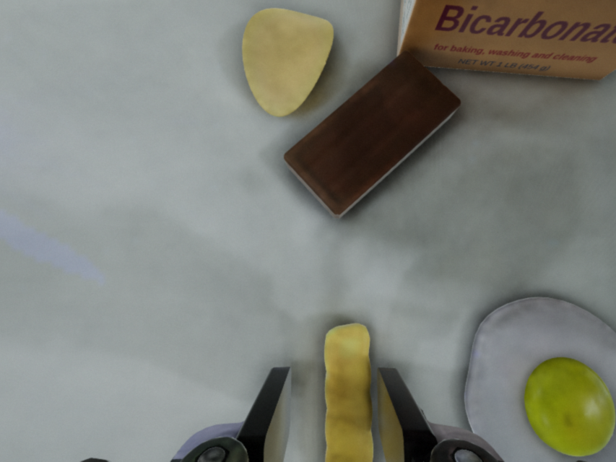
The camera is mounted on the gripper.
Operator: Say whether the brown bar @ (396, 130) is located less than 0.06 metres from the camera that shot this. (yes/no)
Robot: No.
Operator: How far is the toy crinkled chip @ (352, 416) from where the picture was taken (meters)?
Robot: 0.081 metres.
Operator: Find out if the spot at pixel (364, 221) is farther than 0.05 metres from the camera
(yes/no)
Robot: Yes.
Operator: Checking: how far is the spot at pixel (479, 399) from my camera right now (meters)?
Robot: 0.080 metres.
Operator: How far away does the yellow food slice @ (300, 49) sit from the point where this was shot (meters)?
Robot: 0.100 metres.
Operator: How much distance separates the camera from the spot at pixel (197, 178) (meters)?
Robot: 0.109 metres.
